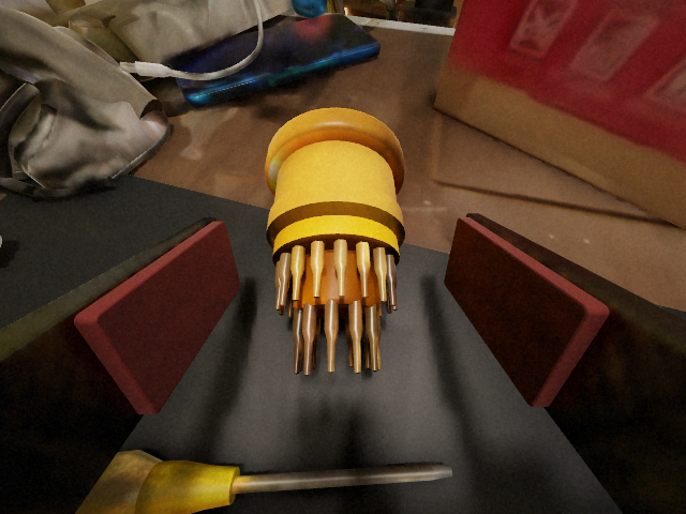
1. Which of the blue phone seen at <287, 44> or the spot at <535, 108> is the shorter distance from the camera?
The spot at <535, 108>
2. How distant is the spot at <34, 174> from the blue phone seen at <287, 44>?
0.185m
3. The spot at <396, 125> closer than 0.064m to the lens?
No
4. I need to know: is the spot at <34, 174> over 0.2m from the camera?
No
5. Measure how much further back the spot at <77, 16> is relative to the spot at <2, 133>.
0.054m
